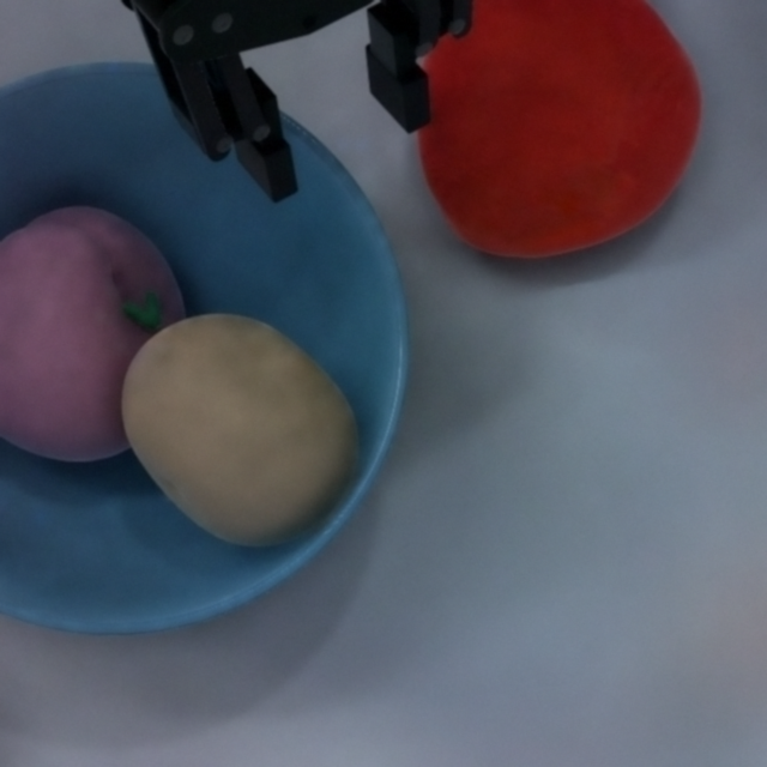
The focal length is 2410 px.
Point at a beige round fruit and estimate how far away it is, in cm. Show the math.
Location: (205, 414)
Edge pixels: (151, 339), (328, 516)
Apparent size = sqrt((328 - 151)^2 + (516 - 339)^2) = 250 px
Actual size: about 6.5 cm
Distance = focal length * actual size / apparent size = 2410 * 6.5 / 250 = 62.7 cm
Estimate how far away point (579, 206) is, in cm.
67.0
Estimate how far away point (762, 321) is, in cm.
70.8
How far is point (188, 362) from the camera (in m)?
0.619
